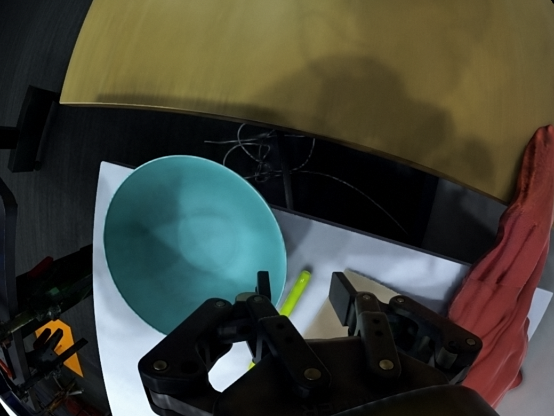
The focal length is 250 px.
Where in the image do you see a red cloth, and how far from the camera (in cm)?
(497, 279), 18.4 cm

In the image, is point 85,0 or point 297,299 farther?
point 85,0

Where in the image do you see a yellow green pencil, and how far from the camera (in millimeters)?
[297,289], 242 millimeters

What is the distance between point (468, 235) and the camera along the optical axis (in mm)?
586

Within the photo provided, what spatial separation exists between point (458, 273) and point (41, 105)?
5.636 ft

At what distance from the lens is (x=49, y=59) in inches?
36.42

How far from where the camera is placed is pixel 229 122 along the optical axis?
0.935 meters

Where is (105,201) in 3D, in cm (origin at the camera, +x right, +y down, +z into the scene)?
(-21.1, -0.9, 25.6)

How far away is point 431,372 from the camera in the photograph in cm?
6.4

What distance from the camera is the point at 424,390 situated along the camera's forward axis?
0.034m

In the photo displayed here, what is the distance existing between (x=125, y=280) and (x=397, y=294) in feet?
0.937

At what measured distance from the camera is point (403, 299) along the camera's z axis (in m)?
0.115

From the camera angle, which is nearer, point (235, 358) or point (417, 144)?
point (417, 144)

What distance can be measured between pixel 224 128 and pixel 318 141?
0.373m

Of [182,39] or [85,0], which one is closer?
[182,39]

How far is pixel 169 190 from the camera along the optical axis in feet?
0.765

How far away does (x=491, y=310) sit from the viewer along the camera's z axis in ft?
0.584

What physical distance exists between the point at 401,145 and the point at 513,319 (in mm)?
239

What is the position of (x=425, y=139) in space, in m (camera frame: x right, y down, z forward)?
(0.160, -0.073, 0.229)
